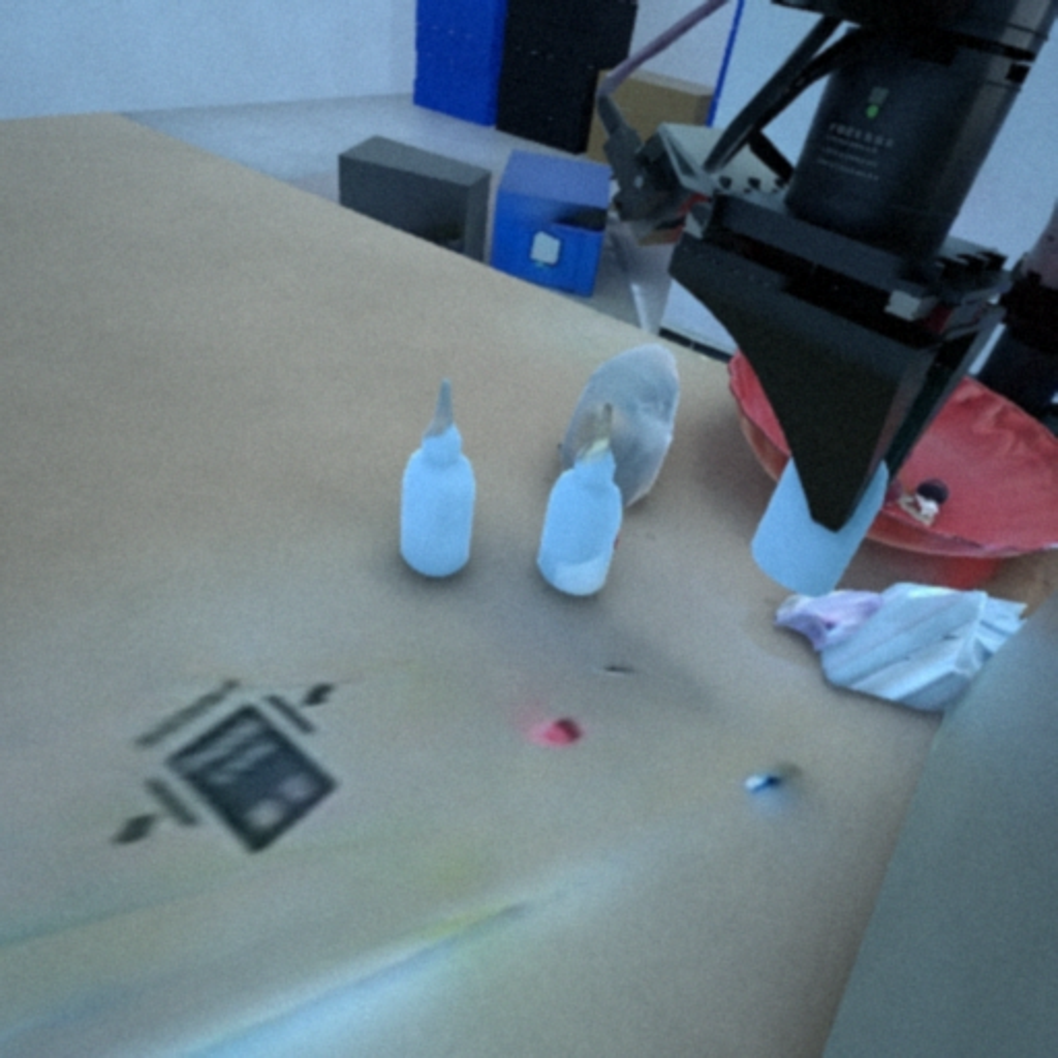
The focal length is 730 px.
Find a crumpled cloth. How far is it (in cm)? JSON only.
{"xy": [914, 664], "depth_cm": 36.5}
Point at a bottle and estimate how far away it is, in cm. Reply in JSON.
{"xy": [579, 550], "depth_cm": 37.9}
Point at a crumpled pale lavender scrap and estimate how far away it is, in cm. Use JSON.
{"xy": [833, 618], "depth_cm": 39.0}
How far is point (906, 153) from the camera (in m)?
0.224
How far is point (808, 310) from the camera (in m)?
0.246
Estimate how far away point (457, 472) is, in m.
0.364
